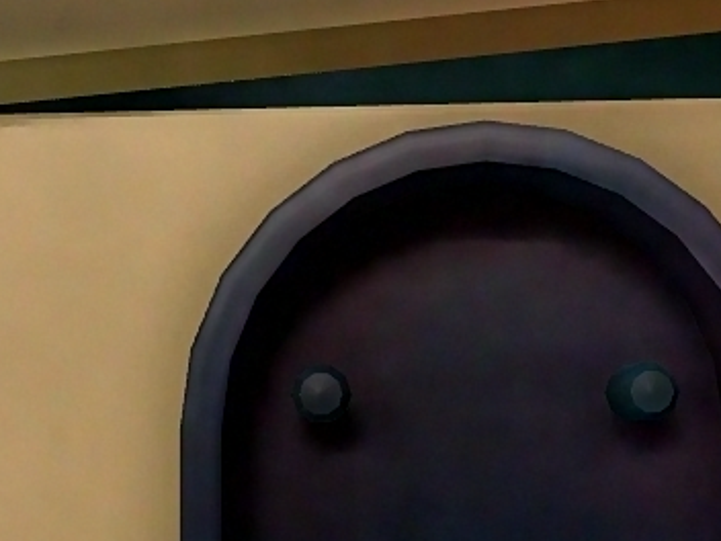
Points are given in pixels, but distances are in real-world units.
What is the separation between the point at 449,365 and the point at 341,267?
12mm

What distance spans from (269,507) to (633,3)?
5.2cm

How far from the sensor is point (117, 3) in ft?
0.34

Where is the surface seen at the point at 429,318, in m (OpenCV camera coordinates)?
(0.006, 0.004, 0.099)

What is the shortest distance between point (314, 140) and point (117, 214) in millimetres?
18

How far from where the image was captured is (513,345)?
3.89 inches

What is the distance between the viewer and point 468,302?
0.10 m

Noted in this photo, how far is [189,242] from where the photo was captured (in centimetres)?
10.2

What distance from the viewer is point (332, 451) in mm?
98

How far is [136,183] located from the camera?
0.10 metres

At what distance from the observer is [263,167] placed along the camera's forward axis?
10.3cm

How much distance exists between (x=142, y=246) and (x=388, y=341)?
2.3cm

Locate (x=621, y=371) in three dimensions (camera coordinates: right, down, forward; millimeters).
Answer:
(21, 8, 96)

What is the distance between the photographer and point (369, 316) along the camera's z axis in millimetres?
99

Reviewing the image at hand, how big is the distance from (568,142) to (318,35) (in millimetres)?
23

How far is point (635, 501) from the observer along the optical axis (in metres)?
0.10

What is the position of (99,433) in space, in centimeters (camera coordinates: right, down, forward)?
(-2.3, 1.4, 10.0)

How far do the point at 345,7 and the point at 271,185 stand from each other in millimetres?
16
